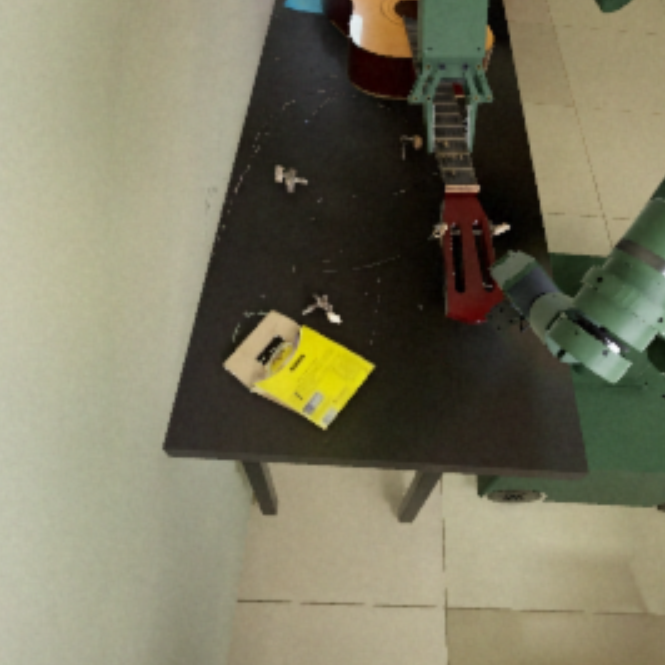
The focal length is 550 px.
Give me a length estimate for the yellow string packet seen at (301, 368). Answer in meters.
0.154m.

Quick one: depth of the yellow string packet seen at (301, 368)? Answer in meters.
0.695m.

0.2m: is the yellow string packet seen at (301, 368) wider than that?
No.

